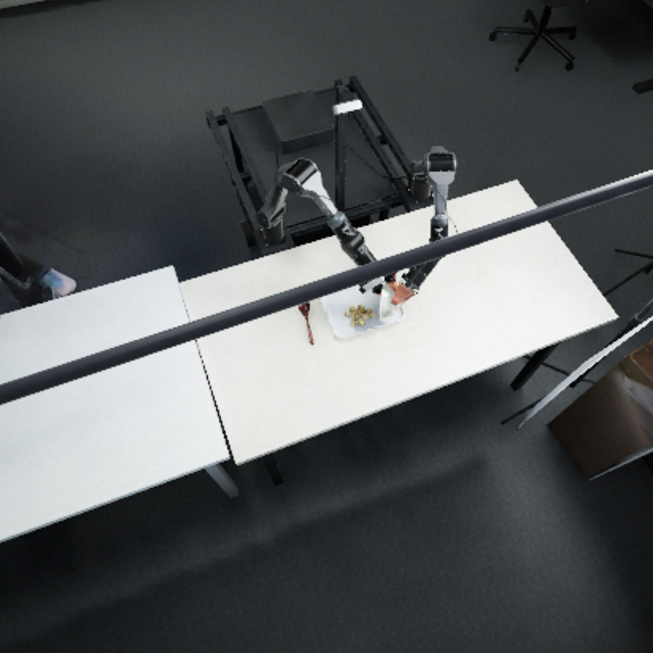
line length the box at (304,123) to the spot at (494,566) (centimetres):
200
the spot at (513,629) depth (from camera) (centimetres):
193
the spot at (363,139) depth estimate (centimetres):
223
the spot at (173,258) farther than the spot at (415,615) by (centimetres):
87
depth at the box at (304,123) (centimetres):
217
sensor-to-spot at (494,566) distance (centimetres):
205
